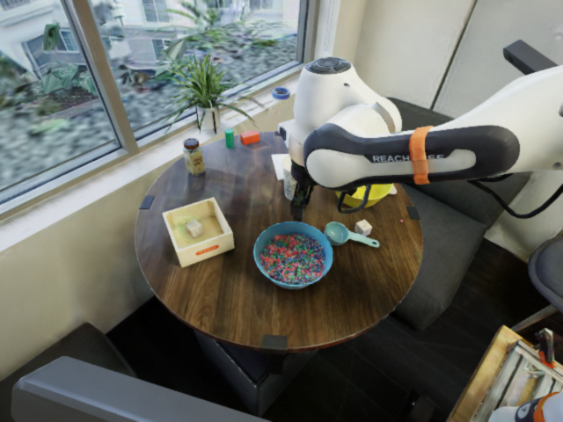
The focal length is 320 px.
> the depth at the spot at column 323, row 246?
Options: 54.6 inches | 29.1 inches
29.1 inches
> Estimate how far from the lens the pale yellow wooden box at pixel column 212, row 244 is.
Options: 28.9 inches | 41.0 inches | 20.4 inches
28.9 inches
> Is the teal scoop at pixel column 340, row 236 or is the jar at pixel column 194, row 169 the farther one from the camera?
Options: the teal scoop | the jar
the jar
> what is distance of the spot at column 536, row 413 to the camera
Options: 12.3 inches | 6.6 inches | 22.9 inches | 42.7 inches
22.9 inches
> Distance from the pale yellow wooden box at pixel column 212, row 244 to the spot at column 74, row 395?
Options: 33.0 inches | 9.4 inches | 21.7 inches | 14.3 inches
21.7 inches
